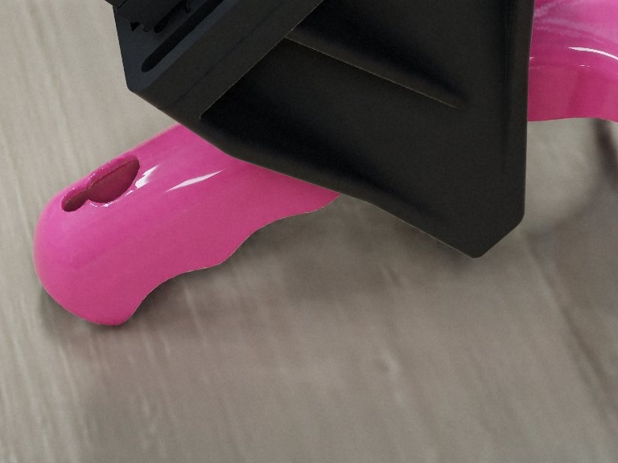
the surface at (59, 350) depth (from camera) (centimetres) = 49.0
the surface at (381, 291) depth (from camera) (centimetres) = 49.3
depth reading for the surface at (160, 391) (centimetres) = 47.9
